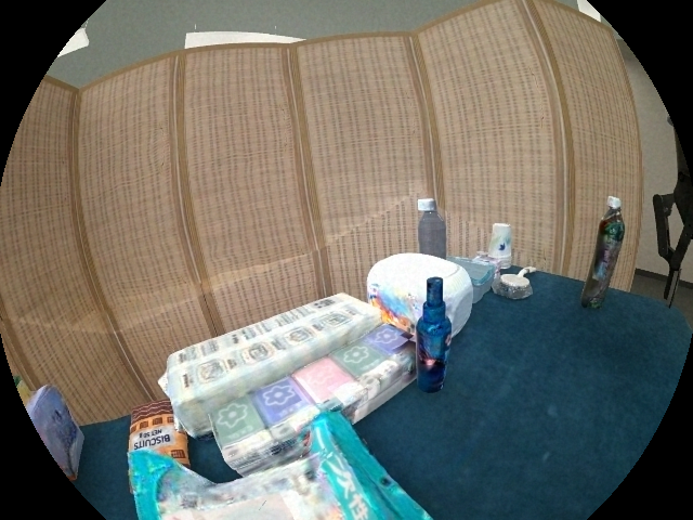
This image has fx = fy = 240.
Report the depth value at the small blue bottle at column 433, row 335.
approximately 23.2 centimetres
does the white paper cups at column 502, row 239 sit closer to the lens than the clear water bottle at column 435, row 230 does
Yes or no?
no
Measure the white long handled utensil at column 518, row 283 to the surface at column 344, row 353, straight line.
approximately 38.9 centimetres
How much distance lies between the surface at column 314, row 440 and the white paper cups at column 502, row 239, point to point?
approximately 65.1 centimetres
Checking: how far is the white long handled utensil at column 518, row 283 from my camera right now?
approximately 42.1 centimetres
For this image, determine the depth of the surface at column 226, row 404.
approximately 21.1 centimetres
Depth of the surface at column 364, row 489 from the viewer?
approximately 12.2 centimetres
